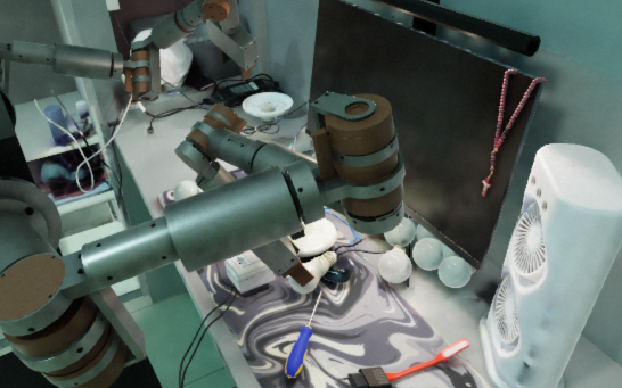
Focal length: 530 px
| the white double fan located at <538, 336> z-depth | 717 mm |
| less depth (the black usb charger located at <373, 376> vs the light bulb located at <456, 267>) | the black usb charger |
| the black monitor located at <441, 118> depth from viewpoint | 865 mm |
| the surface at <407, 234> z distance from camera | 1020 mm |
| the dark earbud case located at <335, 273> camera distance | 957 mm |
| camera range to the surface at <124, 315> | 579 mm |
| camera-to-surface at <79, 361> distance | 540 mm |
